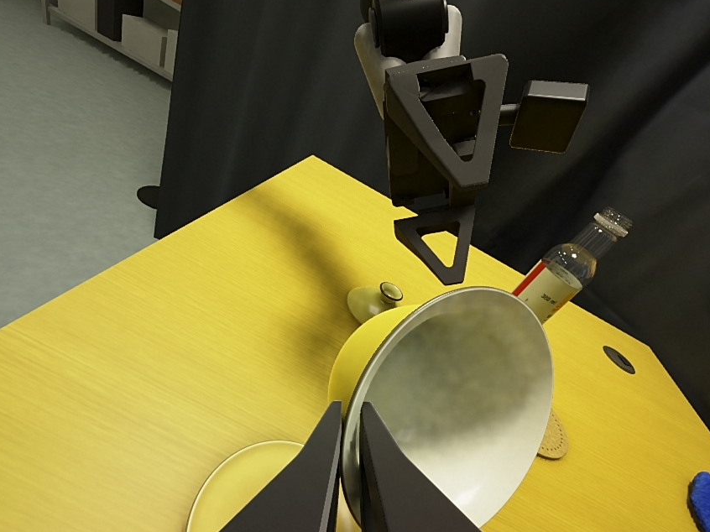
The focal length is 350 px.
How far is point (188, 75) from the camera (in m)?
1.067
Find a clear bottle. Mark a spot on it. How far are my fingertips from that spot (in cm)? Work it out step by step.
Where the fingertips would meet: pixel (350, 416), depth ≈ 11.3 cm
Clear bottle: pixel (555, 280), depth ≈ 43.3 cm
Forward = object depth − fingertip depth = 43.3 − 11.3 = 32.0 cm
Right of the fingertips ≈ 24.8 cm
Down from the fingertips ≈ -7.1 cm
Straight-line distance = √(forward² + right² + down²) = √(32.0² + 24.8² + (-7.1)²) = 41.1 cm
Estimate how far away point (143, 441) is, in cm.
20.4
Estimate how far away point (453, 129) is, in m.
0.257
